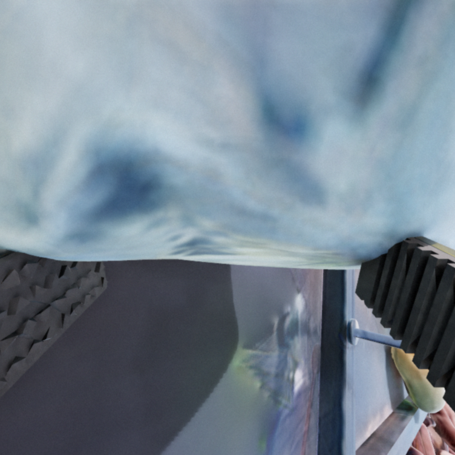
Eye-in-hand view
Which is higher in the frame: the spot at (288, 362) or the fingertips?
The fingertips
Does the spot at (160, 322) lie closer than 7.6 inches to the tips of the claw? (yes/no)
Yes
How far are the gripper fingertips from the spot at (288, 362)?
8.2 inches
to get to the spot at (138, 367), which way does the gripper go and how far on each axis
2.2 inches left / 3.3 inches down / 1.3 inches forward
